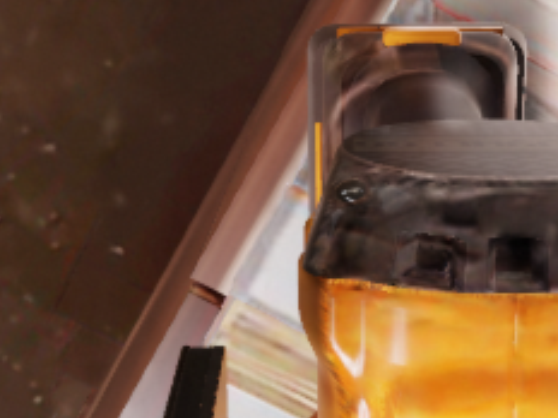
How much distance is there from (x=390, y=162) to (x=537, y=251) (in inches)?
0.98

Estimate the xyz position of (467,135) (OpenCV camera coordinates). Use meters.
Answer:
(0.031, -0.012, 0.163)

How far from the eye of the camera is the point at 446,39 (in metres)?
0.305

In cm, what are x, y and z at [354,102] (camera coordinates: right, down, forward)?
(2.3, -3.3, 30.6)

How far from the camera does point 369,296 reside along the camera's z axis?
137 millimetres

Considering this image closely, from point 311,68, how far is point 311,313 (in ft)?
0.638

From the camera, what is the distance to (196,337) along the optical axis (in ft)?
1.351

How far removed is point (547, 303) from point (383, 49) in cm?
18.6

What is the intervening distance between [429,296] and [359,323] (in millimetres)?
12

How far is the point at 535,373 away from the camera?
0.132 m

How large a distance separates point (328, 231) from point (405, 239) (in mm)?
11

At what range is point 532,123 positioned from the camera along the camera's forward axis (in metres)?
0.173

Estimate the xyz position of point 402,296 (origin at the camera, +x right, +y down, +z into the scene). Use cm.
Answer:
(1.7, 1.2, 13.4)

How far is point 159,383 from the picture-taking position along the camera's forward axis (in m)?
0.419

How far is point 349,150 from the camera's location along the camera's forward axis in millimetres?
152

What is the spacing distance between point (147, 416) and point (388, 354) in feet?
0.995

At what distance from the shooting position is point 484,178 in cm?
13.4

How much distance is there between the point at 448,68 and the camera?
298 mm
